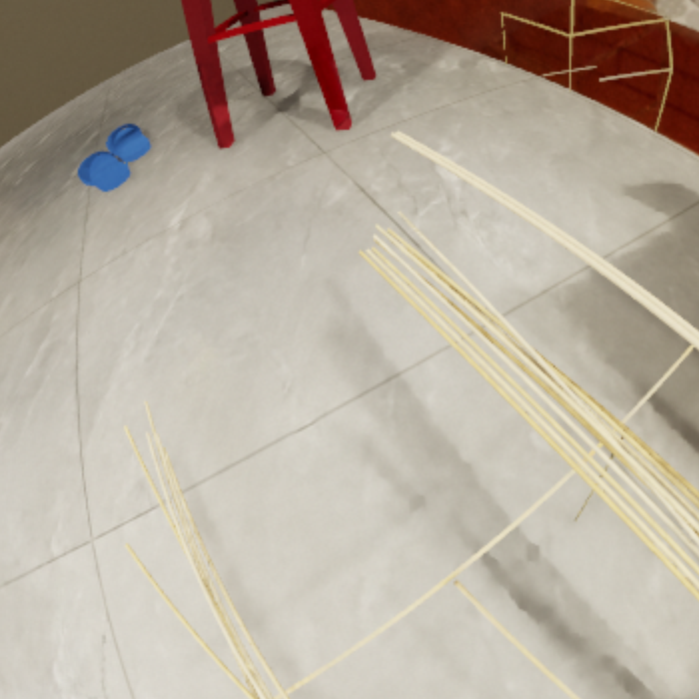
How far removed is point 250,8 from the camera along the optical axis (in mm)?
890

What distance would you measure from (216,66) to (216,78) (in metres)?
0.03

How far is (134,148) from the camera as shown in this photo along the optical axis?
3.588 ft

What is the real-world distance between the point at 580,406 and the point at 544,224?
0.10m

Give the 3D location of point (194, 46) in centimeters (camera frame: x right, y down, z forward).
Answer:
(-33.0, -59.0, 77.9)

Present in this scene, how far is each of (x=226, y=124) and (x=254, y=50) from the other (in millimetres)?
262

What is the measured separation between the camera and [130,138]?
1.17 m

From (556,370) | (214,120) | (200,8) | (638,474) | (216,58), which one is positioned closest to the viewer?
(638,474)

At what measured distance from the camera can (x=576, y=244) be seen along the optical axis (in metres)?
0.20

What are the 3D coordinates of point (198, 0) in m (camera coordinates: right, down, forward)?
(-0.314, -0.648, 0.702)

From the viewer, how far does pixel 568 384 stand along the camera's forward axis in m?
0.23

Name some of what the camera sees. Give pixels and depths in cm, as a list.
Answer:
- thin pale wooden stick (510,206): 23.5 cm

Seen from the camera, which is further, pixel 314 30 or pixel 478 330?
pixel 314 30

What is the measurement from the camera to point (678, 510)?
0.17 m

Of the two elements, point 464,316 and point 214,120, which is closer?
point 464,316

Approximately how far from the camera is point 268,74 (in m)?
1.06

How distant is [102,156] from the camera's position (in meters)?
1.14

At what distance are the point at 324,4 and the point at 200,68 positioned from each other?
10.90 inches
